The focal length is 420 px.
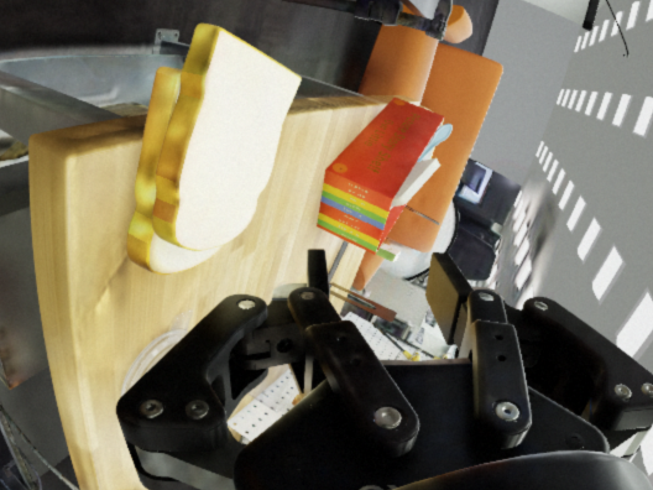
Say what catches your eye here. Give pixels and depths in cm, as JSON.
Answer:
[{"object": "red box", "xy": [391, 149], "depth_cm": 57.7}]

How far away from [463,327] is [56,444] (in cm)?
151.8

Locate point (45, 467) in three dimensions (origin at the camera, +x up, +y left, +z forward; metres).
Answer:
(-0.797, 0.962, 1.076)

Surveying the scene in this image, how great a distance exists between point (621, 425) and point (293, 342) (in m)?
0.097

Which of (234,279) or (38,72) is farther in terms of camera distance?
(38,72)

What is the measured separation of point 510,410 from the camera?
0.249ft

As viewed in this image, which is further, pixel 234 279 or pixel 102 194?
pixel 234 279

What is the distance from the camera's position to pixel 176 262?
0.873 feet

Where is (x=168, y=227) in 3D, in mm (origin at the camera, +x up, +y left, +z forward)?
(10, 87, 220)

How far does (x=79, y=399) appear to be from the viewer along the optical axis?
0.256 metres

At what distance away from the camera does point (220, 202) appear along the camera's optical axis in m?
0.253

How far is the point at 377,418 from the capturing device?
0.073 meters

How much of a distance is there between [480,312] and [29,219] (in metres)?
0.813

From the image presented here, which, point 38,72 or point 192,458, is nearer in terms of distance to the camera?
point 192,458

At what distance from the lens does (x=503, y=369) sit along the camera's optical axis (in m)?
0.088

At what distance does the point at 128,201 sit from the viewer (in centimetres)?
22.4

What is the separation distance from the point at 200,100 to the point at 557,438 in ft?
0.671

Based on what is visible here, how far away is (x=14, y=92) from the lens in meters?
0.301
